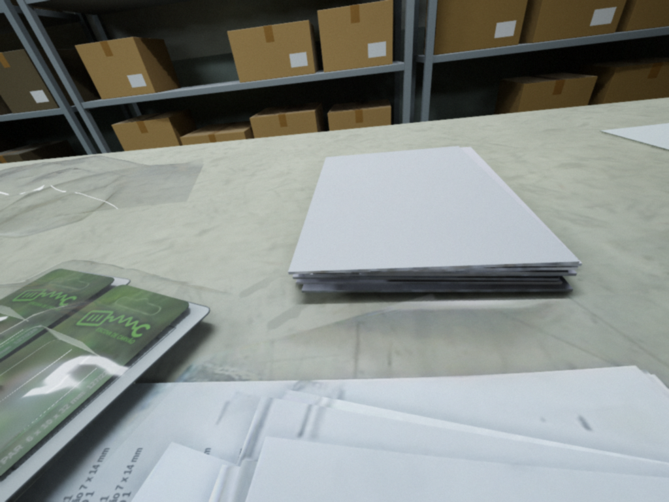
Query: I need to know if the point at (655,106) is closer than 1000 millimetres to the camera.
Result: yes
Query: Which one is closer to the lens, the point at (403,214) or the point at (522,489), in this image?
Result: the point at (522,489)
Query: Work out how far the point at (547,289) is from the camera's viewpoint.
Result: 143 millimetres
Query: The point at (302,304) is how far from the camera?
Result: 156 millimetres
